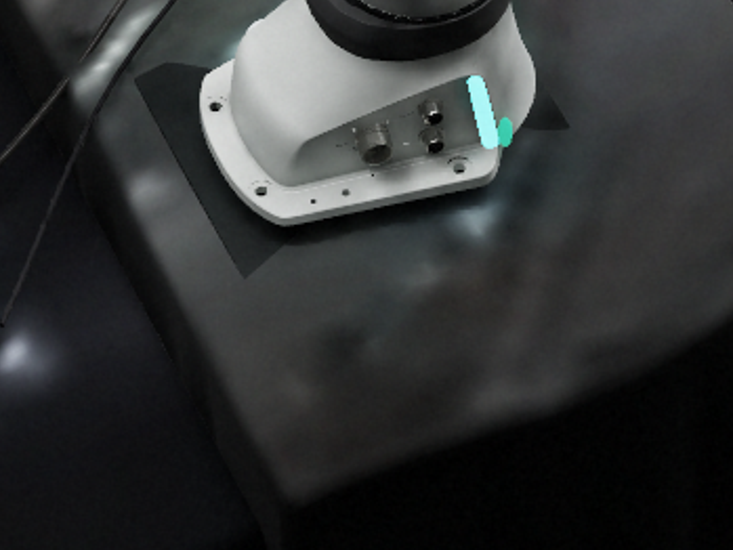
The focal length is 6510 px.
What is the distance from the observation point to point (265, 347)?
4.265m

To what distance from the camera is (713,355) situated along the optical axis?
4.294 meters

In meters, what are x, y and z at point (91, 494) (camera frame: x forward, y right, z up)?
(4.287, -0.181, -0.145)

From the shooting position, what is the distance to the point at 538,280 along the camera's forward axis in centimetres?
428.7

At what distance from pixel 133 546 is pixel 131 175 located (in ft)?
0.879

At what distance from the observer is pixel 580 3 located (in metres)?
4.434

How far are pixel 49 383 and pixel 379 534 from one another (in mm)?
254

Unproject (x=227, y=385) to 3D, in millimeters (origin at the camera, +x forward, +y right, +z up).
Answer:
(4256, -91, -72)

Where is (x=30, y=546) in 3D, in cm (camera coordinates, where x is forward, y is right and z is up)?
(426.4, -22.0, -17.8)

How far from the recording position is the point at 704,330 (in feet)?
14.010

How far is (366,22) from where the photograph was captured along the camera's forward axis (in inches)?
166.53

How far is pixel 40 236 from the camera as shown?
4.332m

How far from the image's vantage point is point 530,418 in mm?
4235

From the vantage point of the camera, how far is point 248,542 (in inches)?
167.93
